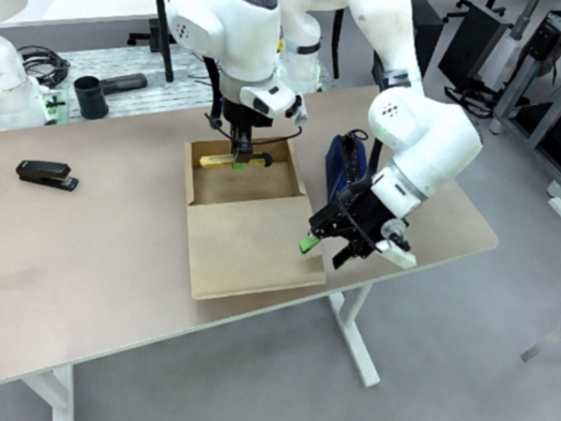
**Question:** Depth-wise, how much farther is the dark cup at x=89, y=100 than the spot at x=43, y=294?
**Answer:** ~44.5 cm

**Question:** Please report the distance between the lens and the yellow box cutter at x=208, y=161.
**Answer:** ~86.3 cm

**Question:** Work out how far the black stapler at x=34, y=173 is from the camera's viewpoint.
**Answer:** ~91.1 cm

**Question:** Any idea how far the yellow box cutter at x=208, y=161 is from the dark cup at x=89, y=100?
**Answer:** ~58.7 cm

